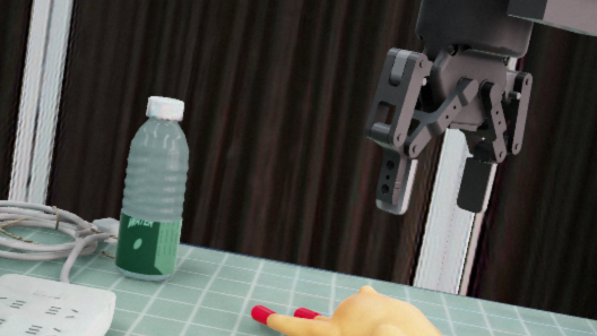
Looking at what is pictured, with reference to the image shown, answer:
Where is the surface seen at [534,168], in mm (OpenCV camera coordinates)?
(309, 0, 1221)

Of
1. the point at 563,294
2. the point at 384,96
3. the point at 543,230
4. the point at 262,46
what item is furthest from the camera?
the point at 563,294

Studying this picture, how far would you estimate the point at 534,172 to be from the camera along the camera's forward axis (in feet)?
4.02

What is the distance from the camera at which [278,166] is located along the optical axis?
116.1cm

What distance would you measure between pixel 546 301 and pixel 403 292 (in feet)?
1.45

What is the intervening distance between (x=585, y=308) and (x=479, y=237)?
13.39 inches

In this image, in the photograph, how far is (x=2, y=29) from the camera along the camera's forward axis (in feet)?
3.82

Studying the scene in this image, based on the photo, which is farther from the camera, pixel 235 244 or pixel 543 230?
pixel 543 230

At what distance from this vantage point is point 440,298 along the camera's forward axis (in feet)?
3.17

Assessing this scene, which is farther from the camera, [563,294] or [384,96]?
[563,294]

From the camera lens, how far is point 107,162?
3.886 ft

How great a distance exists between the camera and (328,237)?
116.3 centimetres

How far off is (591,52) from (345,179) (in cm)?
39.2

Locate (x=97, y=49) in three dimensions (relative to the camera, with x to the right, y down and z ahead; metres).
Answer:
(-0.253, -0.149, 1.164)

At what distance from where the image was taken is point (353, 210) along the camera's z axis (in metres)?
1.15

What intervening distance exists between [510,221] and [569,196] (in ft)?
0.45

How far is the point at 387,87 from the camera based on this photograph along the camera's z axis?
583 mm
